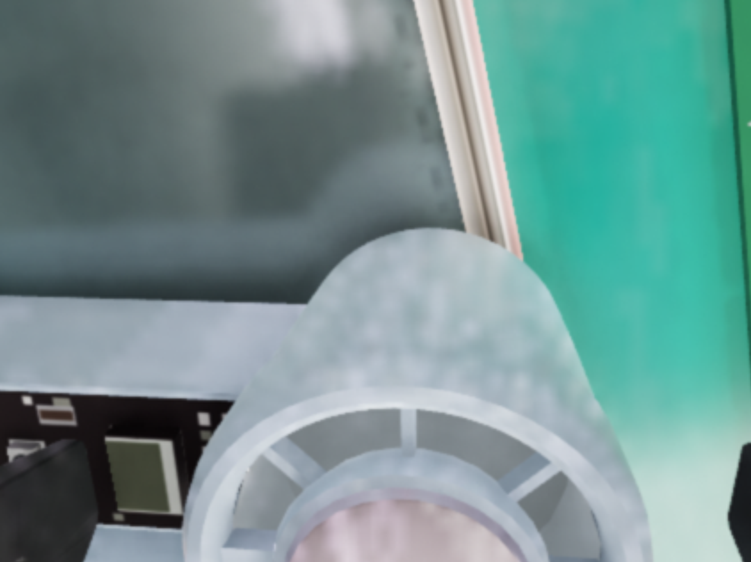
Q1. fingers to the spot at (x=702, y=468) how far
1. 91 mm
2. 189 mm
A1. 1

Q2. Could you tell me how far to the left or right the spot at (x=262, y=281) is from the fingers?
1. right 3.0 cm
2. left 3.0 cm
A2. 2

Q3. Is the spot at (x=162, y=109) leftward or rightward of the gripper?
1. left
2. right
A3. 1

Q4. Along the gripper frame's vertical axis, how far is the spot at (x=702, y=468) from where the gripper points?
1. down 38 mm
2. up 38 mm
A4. 1

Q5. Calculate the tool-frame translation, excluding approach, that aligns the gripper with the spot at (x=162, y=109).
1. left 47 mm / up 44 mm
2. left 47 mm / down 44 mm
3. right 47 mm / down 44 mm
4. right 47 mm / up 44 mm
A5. 1

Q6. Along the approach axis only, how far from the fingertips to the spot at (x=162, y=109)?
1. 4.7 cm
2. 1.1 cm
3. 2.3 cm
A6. 1

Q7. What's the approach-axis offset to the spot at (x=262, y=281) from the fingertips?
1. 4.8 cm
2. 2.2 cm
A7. 1

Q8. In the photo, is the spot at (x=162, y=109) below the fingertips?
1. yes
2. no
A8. 2

